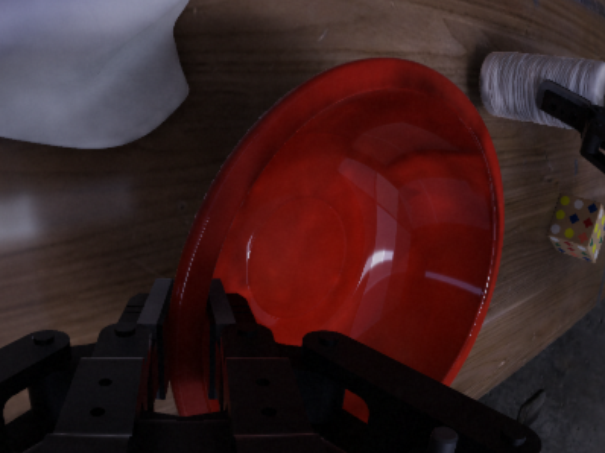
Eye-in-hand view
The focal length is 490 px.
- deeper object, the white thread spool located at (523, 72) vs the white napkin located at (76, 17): The white thread spool
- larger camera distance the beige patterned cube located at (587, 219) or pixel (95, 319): The beige patterned cube located at (587, 219)
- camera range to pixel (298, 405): 76 mm
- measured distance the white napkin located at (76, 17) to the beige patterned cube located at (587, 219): 561 mm
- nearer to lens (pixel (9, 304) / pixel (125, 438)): Pixel (125, 438)
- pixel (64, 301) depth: 209 mm
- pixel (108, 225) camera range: 217 mm
